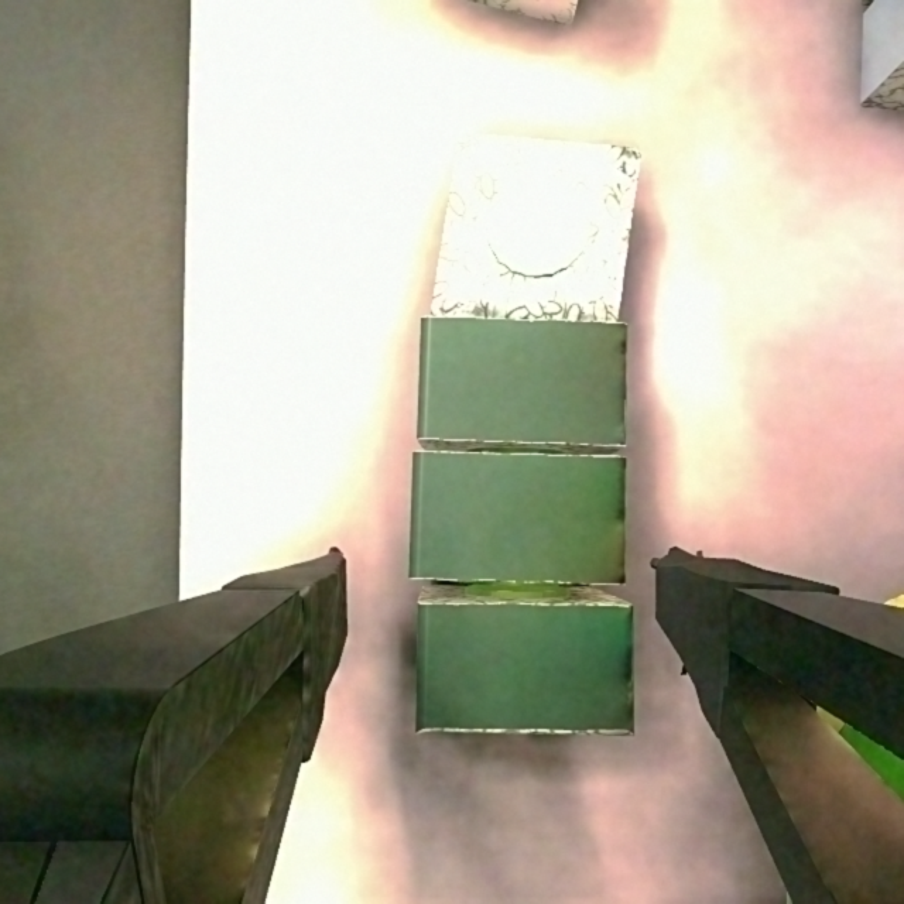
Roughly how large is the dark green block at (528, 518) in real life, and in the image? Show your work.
True size ≈ 3.5 cm
Opposite edges: (411, 516), (625, 520)
Size in the image = sqrt((625 - 411)^2 + (520 - 516)^2) = 214 px
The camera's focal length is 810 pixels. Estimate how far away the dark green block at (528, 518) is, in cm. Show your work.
Depth = focal length * true size / size in the image = 810 * 3.5 / 214 = 13.2 cm
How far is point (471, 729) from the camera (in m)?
0.13
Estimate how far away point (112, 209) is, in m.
0.18
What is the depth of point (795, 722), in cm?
11.1
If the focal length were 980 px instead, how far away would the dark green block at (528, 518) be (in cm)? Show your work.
Depth = focal length * true size / size in the image = 980 * 3.5 / 214 = 16.0 cm
